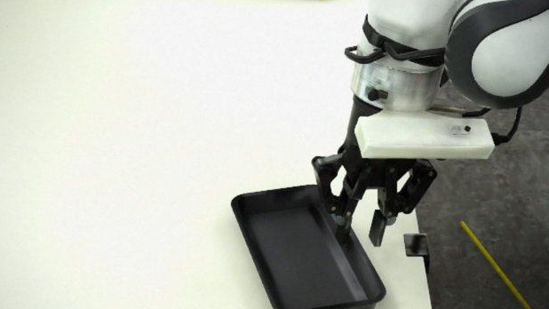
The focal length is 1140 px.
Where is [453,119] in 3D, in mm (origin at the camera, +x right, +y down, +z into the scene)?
(176, -34, 1121)

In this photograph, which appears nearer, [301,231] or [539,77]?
[539,77]

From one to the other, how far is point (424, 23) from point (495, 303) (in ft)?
4.87

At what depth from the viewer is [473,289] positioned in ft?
8.23

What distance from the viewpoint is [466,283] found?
2.53 metres

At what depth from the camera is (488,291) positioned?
2.50 metres

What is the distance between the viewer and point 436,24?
3.591ft

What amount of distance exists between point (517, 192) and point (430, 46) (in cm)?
181.6

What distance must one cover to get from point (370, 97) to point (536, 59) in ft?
0.60

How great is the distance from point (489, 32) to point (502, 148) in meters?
2.09

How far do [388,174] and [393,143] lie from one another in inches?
4.81

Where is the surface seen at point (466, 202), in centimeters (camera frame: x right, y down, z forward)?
(47.5, 11.7, 281.8)

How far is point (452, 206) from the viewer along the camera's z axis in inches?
110.27

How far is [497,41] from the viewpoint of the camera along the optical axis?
1.00 m

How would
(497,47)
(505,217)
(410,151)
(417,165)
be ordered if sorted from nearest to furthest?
(497,47) < (410,151) < (417,165) < (505,217)

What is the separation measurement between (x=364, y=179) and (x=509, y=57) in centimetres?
24.9

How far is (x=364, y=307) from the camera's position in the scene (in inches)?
45.55

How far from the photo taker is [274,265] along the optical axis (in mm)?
1247

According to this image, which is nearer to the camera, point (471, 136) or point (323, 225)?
point (471, 136)

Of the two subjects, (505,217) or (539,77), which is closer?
(539,77)

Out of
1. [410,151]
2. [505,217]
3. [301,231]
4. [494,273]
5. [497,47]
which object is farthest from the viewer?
[505,217]

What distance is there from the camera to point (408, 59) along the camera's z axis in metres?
1.08

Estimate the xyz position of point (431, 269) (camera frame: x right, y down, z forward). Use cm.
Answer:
(35.4, 25.9, 257.3)
